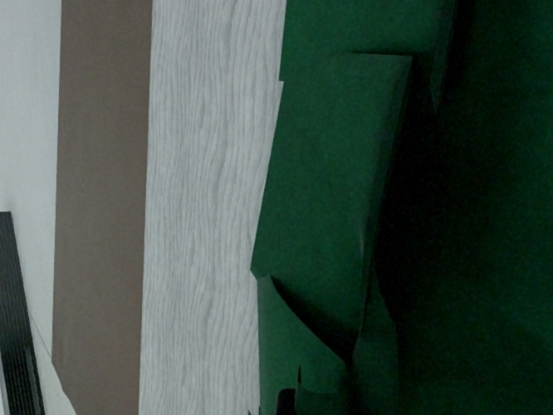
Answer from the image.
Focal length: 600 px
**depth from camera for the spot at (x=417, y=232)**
153 millimetres

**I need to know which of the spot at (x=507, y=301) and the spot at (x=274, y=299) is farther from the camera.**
the spot at (x=274, y=299)

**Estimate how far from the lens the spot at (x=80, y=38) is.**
702 millimetres

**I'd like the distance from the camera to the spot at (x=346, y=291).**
150 millimetres

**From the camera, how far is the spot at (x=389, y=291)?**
163 millimetres

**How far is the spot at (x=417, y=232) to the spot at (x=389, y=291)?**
20 millimetres

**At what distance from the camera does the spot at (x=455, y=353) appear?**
145 millimetres

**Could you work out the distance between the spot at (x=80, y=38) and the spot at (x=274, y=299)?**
612 millimetres

